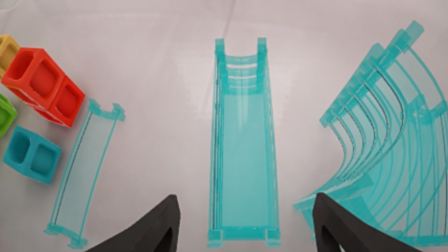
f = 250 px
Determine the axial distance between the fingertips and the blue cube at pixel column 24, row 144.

81 mm.

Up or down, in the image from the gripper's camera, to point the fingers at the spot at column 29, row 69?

Up.

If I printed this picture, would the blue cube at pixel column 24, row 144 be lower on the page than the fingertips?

No.

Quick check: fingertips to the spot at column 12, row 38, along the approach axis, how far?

131 mm.

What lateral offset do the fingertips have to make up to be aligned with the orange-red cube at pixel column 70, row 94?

191 mm left.

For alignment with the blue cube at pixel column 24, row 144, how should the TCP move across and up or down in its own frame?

234 mm left; 37 mm down.

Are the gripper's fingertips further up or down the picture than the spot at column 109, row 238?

Up.

